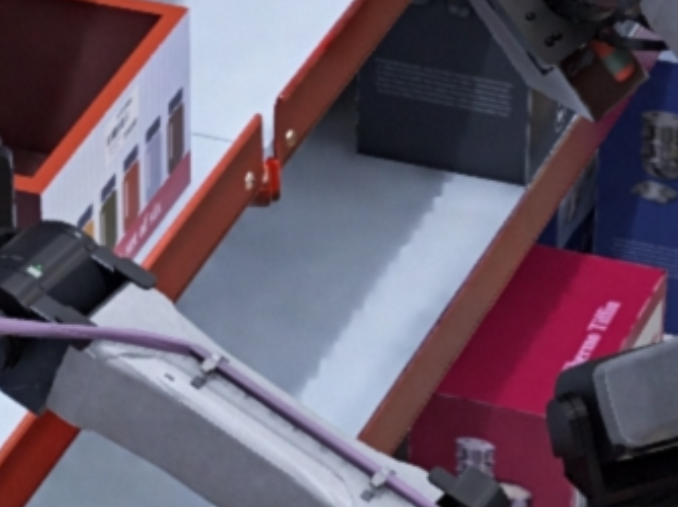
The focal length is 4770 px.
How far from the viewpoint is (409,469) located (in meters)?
2.198

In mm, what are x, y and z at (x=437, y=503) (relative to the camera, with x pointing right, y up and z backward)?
(45, -115, -2194)

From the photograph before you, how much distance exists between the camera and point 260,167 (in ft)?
9.130

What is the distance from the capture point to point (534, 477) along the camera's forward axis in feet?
11.411

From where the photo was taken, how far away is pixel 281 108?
9.167 ft

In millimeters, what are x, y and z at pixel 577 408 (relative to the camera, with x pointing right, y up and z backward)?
(144, -93, -2870)

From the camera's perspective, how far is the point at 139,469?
3.075 m

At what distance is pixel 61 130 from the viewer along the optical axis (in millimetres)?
2759

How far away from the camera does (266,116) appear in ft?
9.249

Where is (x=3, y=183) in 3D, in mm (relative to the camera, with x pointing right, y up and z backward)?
(-164, 34, -2341)

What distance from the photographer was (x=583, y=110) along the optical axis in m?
2.966

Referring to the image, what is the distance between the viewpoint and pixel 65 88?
9.000 ft
